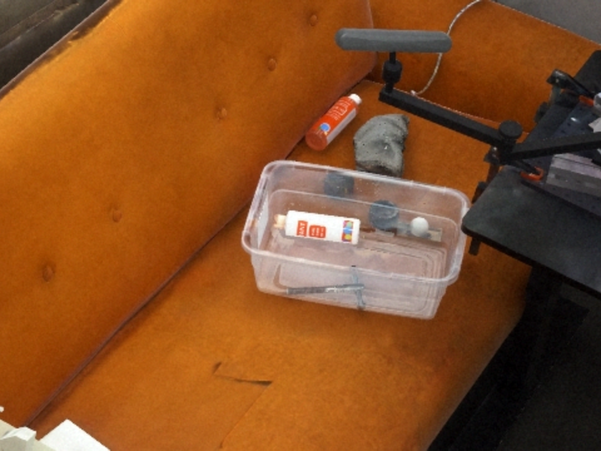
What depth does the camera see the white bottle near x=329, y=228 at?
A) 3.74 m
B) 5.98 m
A)
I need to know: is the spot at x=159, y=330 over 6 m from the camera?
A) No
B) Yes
A)
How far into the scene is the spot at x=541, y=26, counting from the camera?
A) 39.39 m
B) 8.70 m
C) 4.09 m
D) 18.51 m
C)
